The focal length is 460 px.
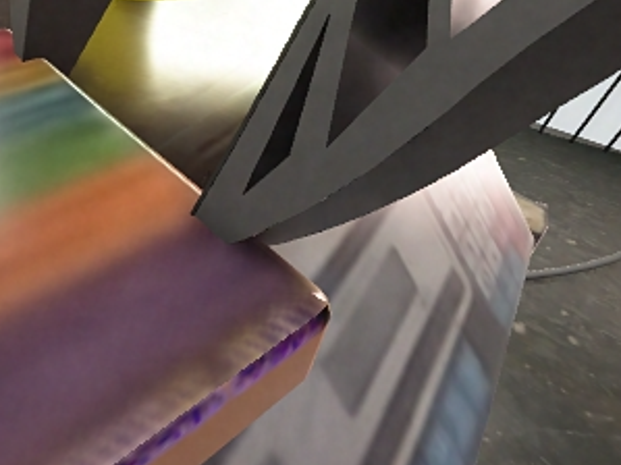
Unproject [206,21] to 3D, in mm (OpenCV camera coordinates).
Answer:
(-41, -79, 164)

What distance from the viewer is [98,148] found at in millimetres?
68

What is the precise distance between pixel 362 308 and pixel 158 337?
0.318ft

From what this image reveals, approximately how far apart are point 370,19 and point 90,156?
44 millimetres

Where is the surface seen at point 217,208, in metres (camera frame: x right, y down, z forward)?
(-0.013, -0.003, 0.060)

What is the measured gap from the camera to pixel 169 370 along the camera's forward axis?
0.046 m

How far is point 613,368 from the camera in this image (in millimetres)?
1556

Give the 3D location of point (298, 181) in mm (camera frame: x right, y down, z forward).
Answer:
(-3, -6, 53)

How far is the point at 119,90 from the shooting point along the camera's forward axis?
0.117m

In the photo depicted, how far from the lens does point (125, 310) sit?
0.049 metres

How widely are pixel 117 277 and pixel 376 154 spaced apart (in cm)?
3.1

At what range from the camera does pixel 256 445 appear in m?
0.101

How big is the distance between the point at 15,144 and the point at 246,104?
70mm

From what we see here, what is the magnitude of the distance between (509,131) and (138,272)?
46 mm

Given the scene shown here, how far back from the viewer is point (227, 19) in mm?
168

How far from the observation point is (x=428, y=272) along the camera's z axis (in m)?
0.175

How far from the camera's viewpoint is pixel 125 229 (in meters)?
0.057
